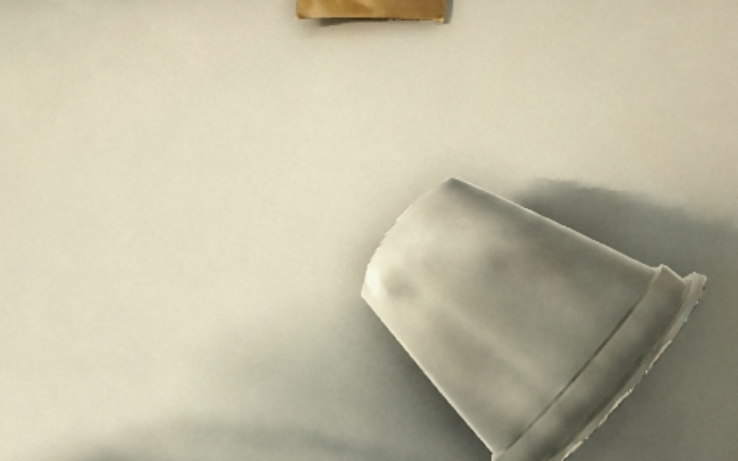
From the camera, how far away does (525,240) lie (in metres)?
0.074

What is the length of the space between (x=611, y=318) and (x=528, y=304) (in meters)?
0.011

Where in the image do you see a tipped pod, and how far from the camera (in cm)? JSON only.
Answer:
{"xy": [554, 317], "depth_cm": 6.5}

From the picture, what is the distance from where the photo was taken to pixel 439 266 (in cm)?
7.5

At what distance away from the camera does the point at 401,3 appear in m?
0.139

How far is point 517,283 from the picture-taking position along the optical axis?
0.227 ft

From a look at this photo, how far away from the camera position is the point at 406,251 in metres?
0.079

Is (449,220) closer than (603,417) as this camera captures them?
No

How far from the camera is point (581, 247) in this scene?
0.074 metres

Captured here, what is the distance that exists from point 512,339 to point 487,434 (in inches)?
0.76

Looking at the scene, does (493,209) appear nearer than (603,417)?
No

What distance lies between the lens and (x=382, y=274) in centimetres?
8.2

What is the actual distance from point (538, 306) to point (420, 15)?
0.109 m

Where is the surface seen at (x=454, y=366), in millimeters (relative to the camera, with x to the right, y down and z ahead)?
(15, 24, 73)

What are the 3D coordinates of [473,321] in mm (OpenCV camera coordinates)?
(17, 15, 70)

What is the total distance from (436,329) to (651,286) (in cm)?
3.3

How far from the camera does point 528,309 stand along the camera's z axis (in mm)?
67
